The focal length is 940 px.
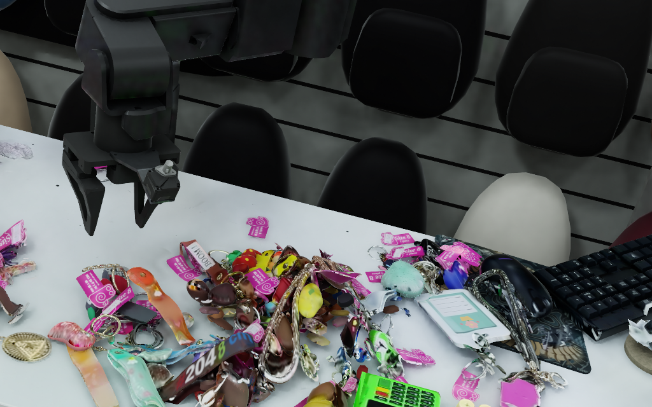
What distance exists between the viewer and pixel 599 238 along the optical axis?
2471mm

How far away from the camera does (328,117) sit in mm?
2446

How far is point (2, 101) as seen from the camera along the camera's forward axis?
2379 mm

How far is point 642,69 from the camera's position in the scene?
200.5cm

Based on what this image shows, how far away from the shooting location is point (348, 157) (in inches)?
90.02

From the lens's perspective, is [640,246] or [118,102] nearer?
[118,102]

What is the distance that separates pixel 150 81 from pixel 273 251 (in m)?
0.302

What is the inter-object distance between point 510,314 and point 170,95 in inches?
18.36

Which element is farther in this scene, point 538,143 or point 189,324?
point 538,143

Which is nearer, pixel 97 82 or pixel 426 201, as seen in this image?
pixel 97 82

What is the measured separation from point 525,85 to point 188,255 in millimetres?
1131

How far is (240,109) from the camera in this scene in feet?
7.559

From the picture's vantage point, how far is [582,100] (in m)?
2.000

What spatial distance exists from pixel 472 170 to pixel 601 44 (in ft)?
1.876

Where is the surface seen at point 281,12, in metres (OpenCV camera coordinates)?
(-0.049, -0.207, 1.019)

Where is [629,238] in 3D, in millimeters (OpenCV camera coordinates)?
(728, 83, 2261)

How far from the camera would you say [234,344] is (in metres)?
0.931
